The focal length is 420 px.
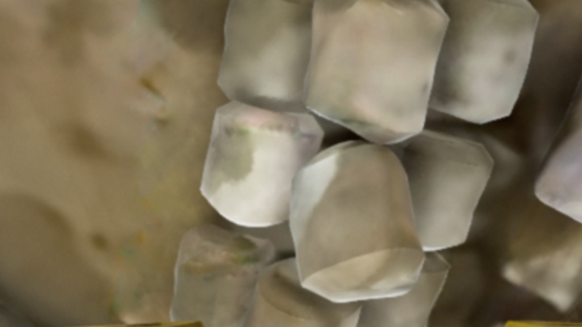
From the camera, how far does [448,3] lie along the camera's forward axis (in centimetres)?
13.4

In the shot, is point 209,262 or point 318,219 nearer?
point 318,219

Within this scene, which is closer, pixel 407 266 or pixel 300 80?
pixel 407 266

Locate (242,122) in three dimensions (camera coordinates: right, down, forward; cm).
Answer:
(-1.6, -1.4, 14.5)

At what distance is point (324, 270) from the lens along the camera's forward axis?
121mm

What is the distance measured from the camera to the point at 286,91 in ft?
0.49

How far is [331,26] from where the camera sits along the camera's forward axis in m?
0.12

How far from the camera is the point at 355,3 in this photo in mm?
115

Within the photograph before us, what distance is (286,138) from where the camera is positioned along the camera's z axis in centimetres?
14.6

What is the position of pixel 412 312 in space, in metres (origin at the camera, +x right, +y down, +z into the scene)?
(0.049, 0.061, 0.164)

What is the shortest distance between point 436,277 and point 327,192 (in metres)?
0.07

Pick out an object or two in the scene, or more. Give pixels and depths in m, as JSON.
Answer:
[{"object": "clay pellet", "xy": [363, 219], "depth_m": 0.120}]

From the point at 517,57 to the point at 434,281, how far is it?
0.09m

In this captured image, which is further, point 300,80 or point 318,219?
point 300,80

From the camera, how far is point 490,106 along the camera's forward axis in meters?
0.14

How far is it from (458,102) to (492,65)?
1.5cm

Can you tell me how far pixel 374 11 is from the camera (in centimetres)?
11.3

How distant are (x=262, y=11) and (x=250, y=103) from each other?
3.2 cm
